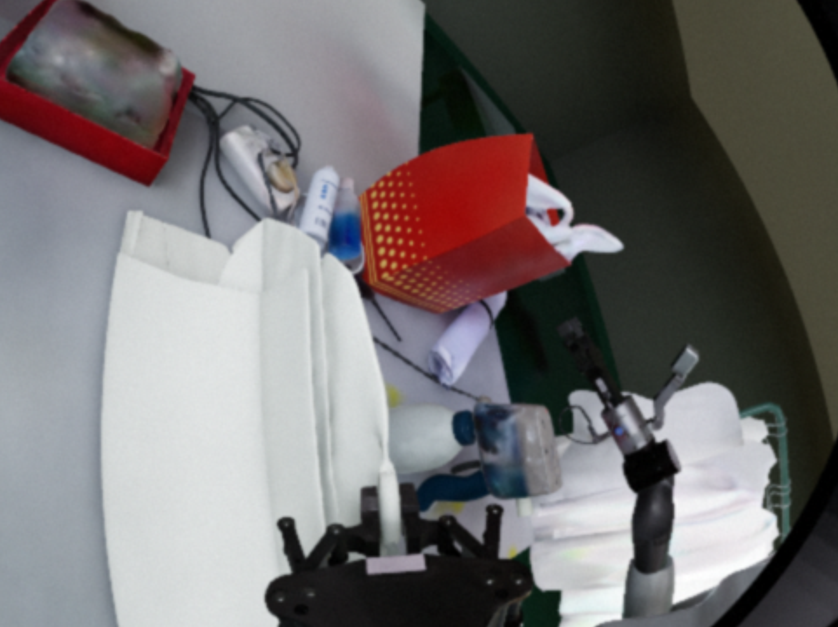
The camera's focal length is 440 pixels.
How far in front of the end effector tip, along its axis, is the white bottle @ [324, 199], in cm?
roughly 40.5 centimetres
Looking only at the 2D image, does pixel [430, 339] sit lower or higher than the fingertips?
higher
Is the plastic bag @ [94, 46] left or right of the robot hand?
left
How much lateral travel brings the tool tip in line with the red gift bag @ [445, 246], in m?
0.098 metres to the right
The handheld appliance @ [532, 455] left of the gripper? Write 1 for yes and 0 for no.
0
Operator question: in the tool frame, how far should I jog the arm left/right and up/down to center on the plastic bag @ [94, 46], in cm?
26.2 centimetres to the left / 29.2 centimetres up
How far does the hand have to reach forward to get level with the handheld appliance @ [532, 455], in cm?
roughly 19.9 centimetres
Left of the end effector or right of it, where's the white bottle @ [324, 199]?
left
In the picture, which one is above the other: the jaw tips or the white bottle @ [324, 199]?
the white bottle @ [324, 199]
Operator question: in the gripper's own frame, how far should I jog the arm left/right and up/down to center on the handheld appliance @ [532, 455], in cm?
16.3 centimetres to the right / 12.7 centimetres down
